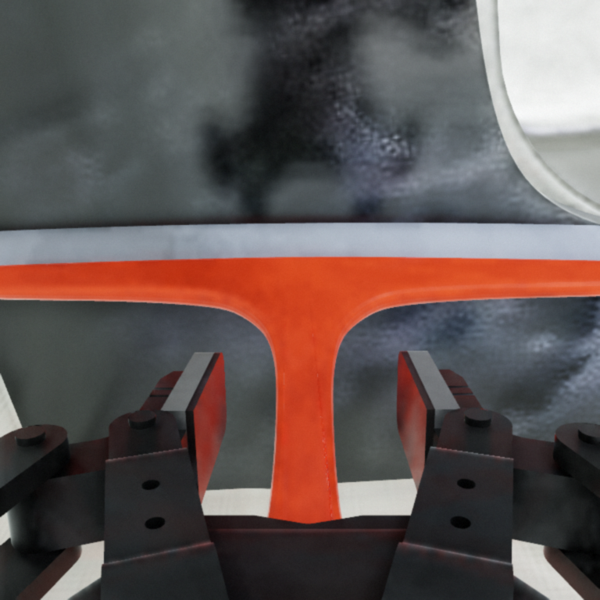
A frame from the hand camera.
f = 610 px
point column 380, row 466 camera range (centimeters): 26.8
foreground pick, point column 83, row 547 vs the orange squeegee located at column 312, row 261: orange squeegee located at column 312, row 261
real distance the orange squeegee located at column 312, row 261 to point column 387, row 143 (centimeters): 4.8
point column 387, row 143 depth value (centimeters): 20.8
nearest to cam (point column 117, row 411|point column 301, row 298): point column 301, row 298
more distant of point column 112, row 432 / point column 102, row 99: point column 102, row 99
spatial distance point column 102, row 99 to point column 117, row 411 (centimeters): 12.6
